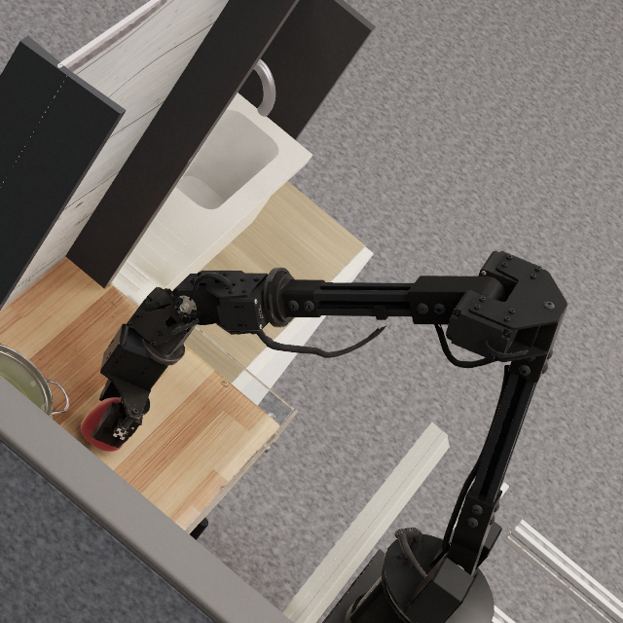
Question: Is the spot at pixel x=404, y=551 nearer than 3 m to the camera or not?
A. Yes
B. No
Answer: A. Yes

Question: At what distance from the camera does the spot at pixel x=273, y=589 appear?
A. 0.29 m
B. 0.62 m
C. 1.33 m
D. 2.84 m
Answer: D. 2.84 m

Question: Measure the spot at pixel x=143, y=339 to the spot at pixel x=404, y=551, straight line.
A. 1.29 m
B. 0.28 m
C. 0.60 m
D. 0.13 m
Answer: B. 0.28 m

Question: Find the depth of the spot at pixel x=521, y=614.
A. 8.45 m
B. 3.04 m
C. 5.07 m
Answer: B. 3.04 m

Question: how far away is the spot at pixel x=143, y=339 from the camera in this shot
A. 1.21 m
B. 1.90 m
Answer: B. 1.90 m

